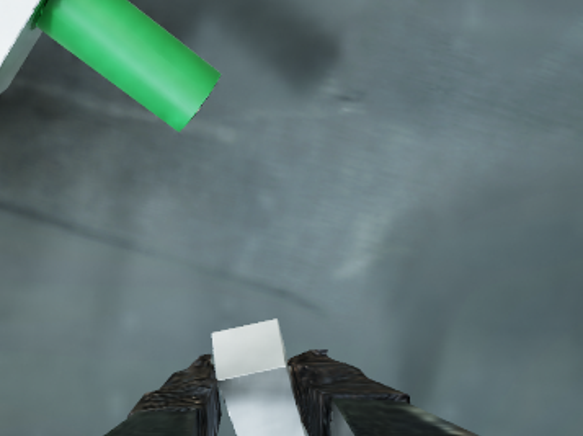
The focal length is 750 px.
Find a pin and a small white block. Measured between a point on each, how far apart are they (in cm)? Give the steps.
Pin: pixel (137, 62), depth ~ 14.0 cm
Small white block: pixel (263, 369), depth ~ 13.2 cm
Offset in the image plane ~ 6.1 cm
Depth offset = 14.0 - 13.2 = 0.8 cm
Distance = sqrt(offset in the image plane**2 + depth offset**2) = sqrt(6.1**2 + 0.8**2) = 6.2 cm
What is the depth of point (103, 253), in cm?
21.5
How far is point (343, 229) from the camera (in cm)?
20.7
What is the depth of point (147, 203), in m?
0.207
